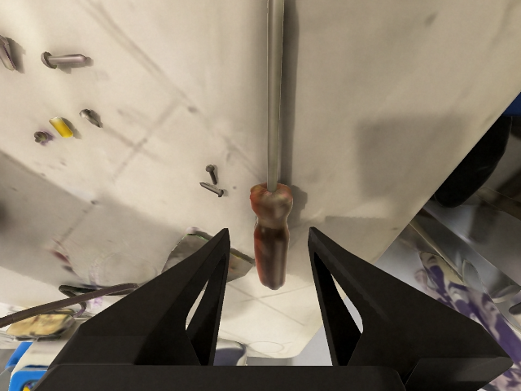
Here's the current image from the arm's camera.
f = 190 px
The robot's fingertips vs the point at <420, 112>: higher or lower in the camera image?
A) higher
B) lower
B
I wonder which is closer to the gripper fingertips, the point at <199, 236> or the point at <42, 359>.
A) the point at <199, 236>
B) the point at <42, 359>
A
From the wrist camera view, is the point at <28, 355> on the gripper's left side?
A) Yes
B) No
A
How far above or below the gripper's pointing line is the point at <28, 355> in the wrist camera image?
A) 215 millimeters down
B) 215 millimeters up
A
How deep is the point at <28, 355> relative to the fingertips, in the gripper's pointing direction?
16 millimeters
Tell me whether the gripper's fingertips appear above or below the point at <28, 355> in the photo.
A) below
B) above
B
